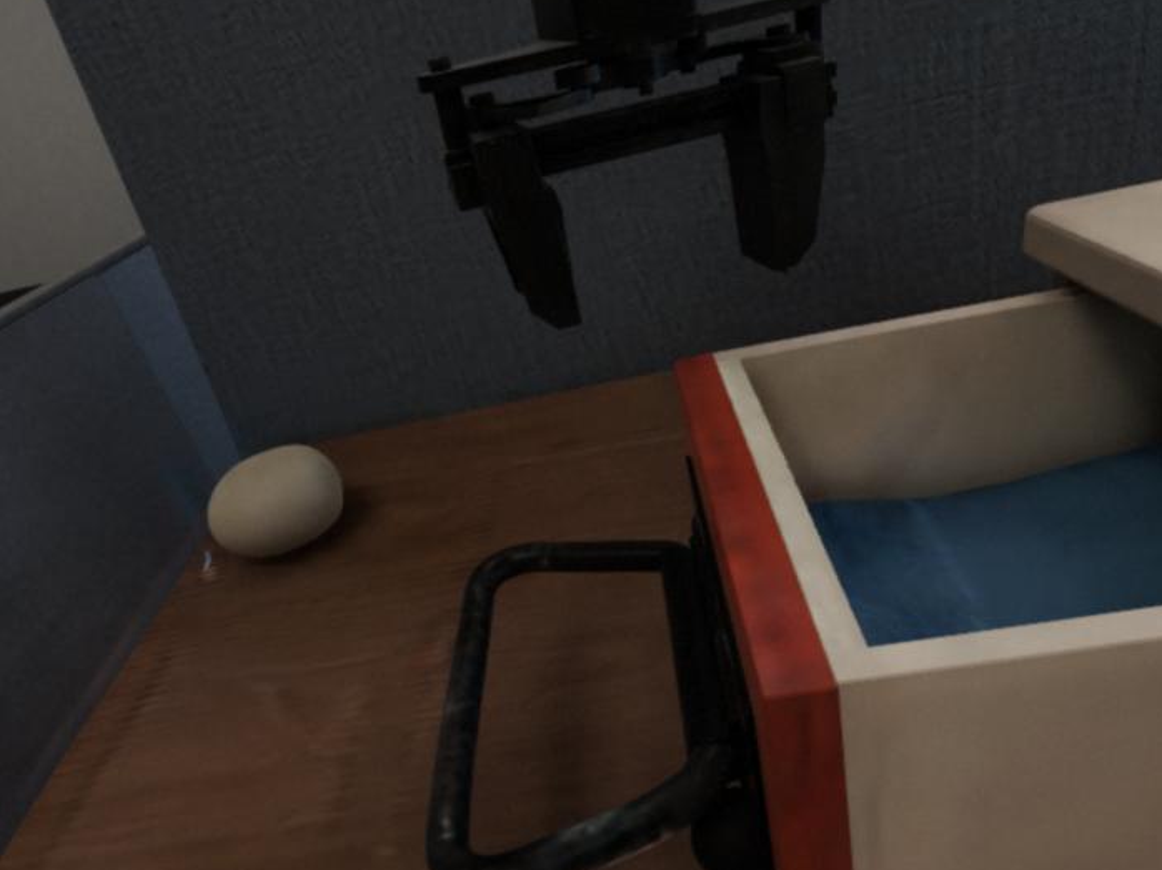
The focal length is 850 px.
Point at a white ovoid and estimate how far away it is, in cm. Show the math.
Location: (267, 504)
Endpoints: (211, 533), (336, 470)
Span in pixels = sqrt((336 - 211)**2 + (533 - 470)**2) = 140 px
True span ~ 5.2 cm
Distance from the camera = focal length * true span / span in pixels = 850 * 5.2 / 140 = 31.6 cm
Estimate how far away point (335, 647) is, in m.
0.277
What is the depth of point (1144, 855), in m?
0.122
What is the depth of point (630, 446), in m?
0.357
